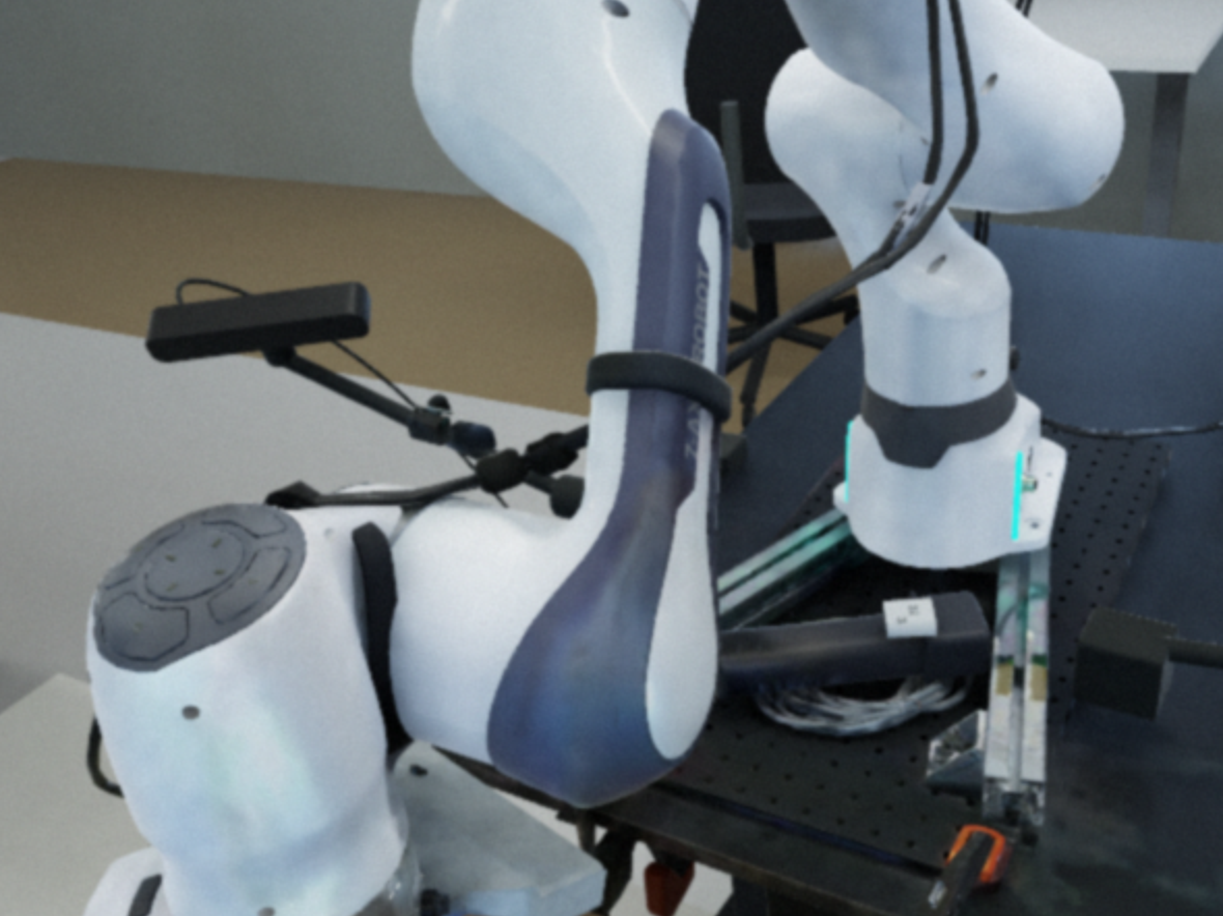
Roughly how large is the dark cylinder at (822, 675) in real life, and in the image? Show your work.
Actual span ≈ 20.5 cm
Opposite edges: (720, 698), (990, 640)
Span in the image = sqrt((990 - 720)^2 + (698 - 640)^2) = 276 px
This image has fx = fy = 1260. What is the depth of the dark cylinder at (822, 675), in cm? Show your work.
Distance = focal length * actual span / span in the image = 1260 * 20.5 / 276 = 93.6 cm
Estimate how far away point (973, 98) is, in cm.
54.4
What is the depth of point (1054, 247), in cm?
173.6
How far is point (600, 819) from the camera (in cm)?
91.7
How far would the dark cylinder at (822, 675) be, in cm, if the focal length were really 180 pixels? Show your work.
Distance = focal length * actual span / span in the image = 180 * 20.5 / 276 = 13.4 cm
